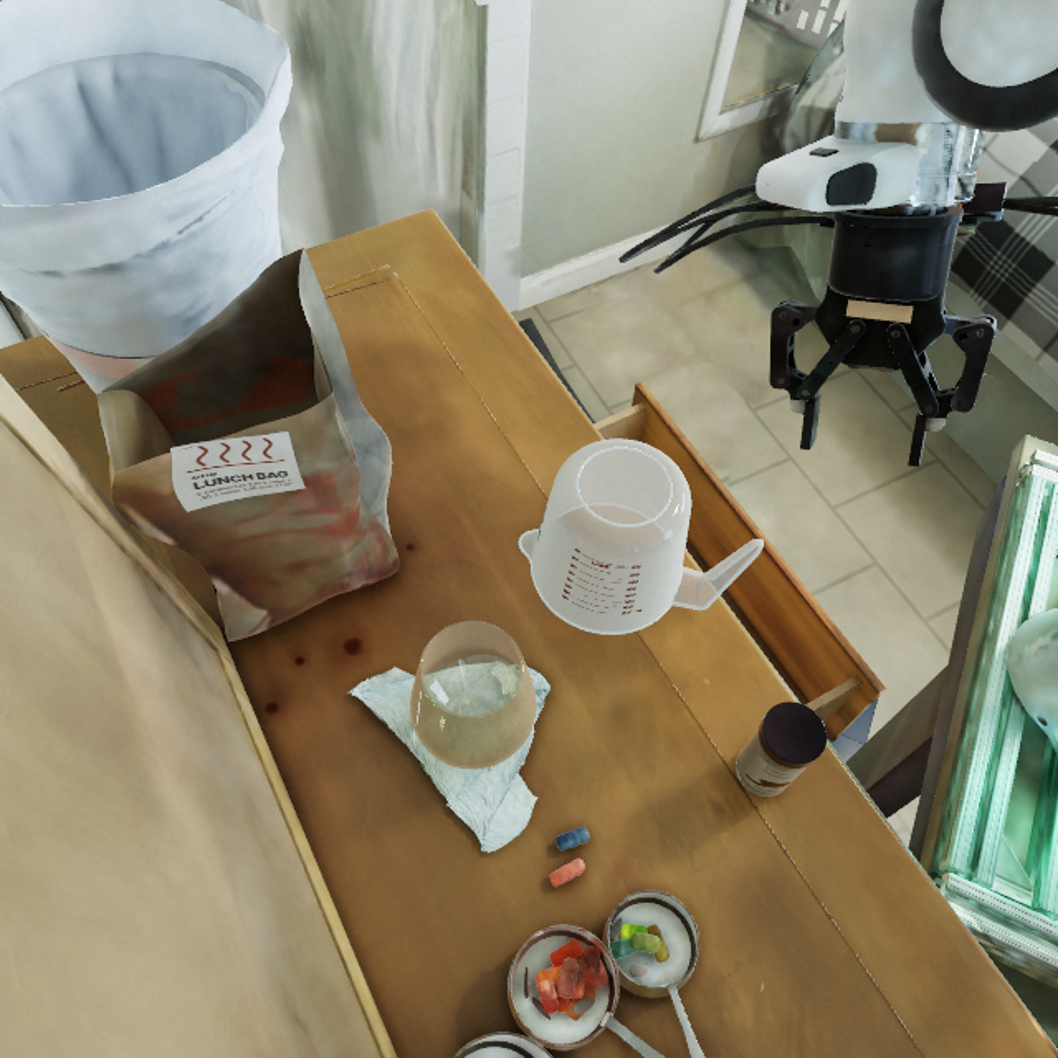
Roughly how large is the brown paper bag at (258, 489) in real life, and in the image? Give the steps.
Real size ≈ 22.5 cm
Edges: (191, 335), (310, 607)
Size in pixels = sqrt((310 - 191)^2 + (607 - 335)^2) = 297 px
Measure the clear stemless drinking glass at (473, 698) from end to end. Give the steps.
Real size ≈ 10.4 cm
Edges: (473, 621), (473, 768)
Size in pixels = 768 - 621 = 147 px
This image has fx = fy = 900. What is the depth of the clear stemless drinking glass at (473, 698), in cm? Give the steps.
Depth = focal length * real size / size in pixels = 900 * 10.4 / 147 = 63.7 cm
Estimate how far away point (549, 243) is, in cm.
204.9
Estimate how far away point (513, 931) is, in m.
0.624
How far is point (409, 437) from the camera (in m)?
0.847
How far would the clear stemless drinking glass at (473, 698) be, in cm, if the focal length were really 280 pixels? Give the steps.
Depth = focal length * real size / size in pixels = 280 * 10.4 / 147 = 19.8 cm
